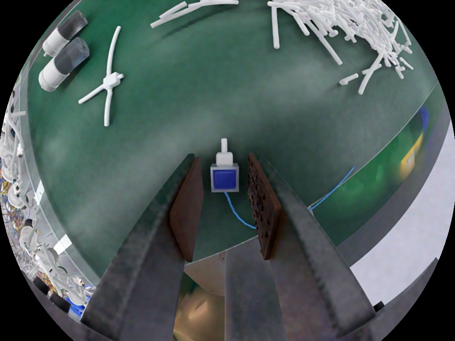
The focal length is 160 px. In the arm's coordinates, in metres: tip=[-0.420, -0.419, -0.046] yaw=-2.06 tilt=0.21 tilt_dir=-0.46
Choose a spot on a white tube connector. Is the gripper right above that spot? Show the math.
White tube connector: pixel (109, 84)
Going straight down, the gripper lands at: (224, 171)
Offset right in the image ≈ -0.079 m
Offset up in the image ≈ 0.068 m
Image right, in the arm's axes = (cos(yaw), sin(yaw)) = (cos(-2.06), sin(-2.06)) = (-0.470, -0.883)
Image up, in the arm's axes = (-sin(yaw), cos(yaw)) = (0.883, -0.470)
Move = offset right · image right + offset up · image up = -0.079 · (-0.470, -0.883) + 0.068 · (0.883, -0.470) = (0.097, 0.038) m
New position = tip + move = (-0.420, -0.419) + (0.097, 0.038) = (-0.323, -0.381) m
Distance to move = √(0.097² + 0.038²) = 0.104 m
Lined up (within 0.02 m)? 0.104 ≥ 0.02, so no
